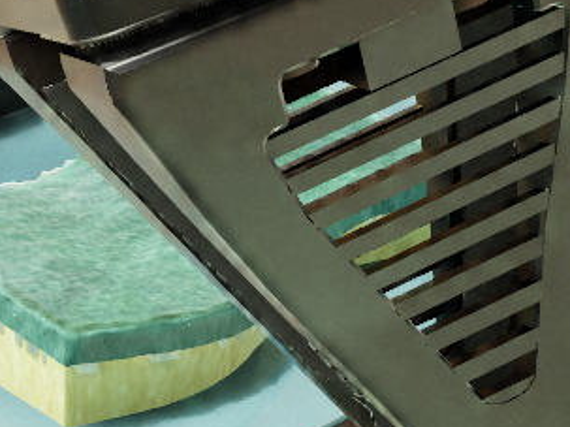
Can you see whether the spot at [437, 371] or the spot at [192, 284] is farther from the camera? The spot at [192, 284].
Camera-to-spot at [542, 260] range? Approximately 371mm.
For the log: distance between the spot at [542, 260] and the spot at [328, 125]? Approximately 36mm.
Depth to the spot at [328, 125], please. Approximately 350mm.
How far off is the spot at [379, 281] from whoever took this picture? Approximately 362mm.
